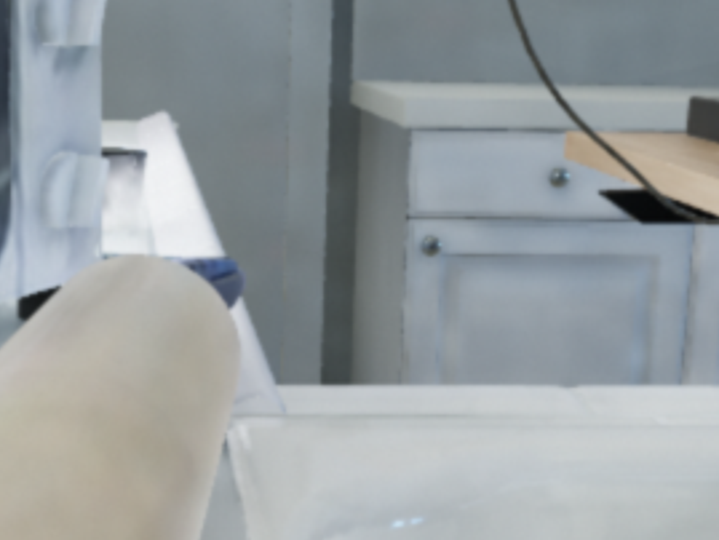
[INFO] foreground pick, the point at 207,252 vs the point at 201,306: point at 201,306
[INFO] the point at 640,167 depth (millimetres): 1631
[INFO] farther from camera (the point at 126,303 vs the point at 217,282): point at 217,282
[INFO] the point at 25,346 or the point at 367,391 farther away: point at 367,391
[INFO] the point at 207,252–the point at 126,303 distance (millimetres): 420
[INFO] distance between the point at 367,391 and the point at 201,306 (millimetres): 131
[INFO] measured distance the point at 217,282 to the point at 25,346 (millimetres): 234
